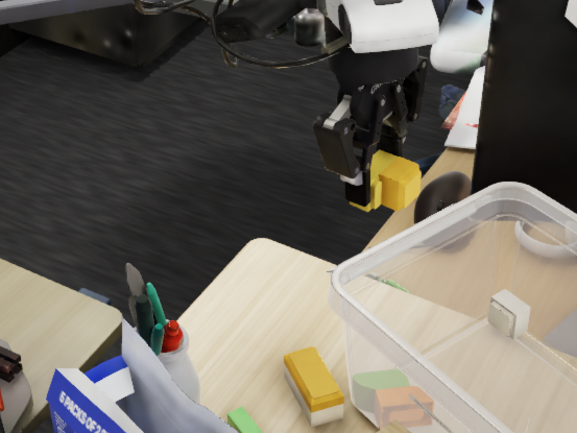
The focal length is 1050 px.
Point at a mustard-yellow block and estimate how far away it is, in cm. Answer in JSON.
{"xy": [310, 379], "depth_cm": 95.8}
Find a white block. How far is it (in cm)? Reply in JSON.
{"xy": [501, 314], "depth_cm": 101.7}
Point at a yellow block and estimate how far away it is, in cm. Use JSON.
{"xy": [393, 183], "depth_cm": 89.7}
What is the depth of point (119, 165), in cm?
277.0
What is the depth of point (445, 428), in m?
0.83
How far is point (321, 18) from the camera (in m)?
1.16
